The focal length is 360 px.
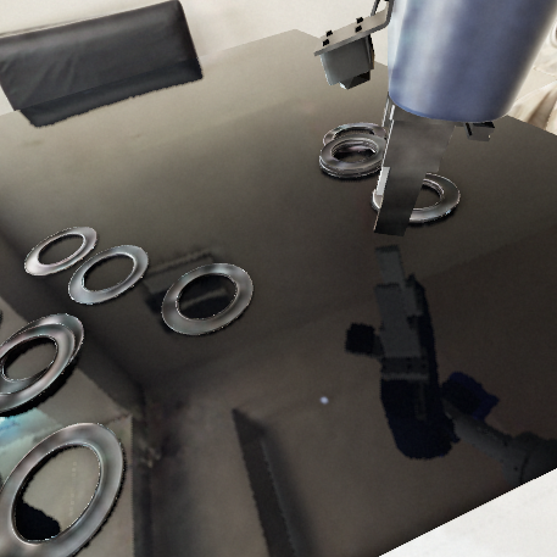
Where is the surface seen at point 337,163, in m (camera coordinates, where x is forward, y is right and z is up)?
(0.345, 0.056, 0.109)

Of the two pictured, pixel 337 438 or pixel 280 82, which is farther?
pixel 280 82

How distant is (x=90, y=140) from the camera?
530 millimetres

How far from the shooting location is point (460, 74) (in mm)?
114

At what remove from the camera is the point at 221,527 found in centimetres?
16.1

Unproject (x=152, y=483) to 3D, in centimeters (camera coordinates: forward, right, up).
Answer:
(17.9, -6.1, -10.0)

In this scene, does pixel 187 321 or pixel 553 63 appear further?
pixel 553 63

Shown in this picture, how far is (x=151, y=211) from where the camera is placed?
1.180ft

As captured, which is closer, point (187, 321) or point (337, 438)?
point (337, 438)

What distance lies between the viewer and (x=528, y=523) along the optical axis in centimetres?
13.8

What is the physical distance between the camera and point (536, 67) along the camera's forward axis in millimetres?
496

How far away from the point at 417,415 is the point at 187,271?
191 mm

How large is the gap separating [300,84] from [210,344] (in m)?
0.455

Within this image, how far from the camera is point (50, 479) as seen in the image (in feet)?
0.625

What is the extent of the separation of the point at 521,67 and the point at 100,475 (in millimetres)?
243

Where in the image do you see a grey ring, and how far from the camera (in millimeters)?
(244, 279), 265 millimeters

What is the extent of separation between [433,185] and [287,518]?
261 millimetres

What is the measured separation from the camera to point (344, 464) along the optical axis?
16.9 centimetres
